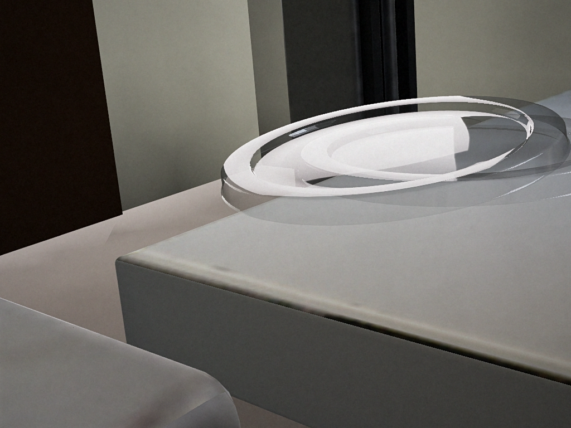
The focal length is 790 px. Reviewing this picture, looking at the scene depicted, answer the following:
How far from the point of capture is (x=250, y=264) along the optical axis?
21.6cm

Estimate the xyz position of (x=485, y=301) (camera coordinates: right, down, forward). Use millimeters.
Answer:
(46, 20, 180)

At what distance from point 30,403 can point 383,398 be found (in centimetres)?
7.4

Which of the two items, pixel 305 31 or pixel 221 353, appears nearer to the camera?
pixel 221 353

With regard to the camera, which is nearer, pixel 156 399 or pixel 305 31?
pixel 156 399

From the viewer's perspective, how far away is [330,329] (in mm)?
179

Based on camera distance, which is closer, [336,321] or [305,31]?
[336,321]

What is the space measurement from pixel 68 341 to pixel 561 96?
1.143 ft

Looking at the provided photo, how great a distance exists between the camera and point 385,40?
837 millimetres

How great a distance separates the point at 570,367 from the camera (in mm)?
148

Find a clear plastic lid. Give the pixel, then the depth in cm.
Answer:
[362, 156], 28.0 cm

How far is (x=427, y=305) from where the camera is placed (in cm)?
18.0

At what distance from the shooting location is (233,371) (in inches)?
8.12

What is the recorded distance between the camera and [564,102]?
1.375 feet

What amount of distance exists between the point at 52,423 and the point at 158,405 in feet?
0.060

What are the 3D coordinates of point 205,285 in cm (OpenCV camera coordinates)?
(-2.1, 1.9, 20.5)

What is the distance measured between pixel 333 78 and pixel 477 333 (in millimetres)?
696

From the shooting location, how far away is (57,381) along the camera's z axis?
0.150m
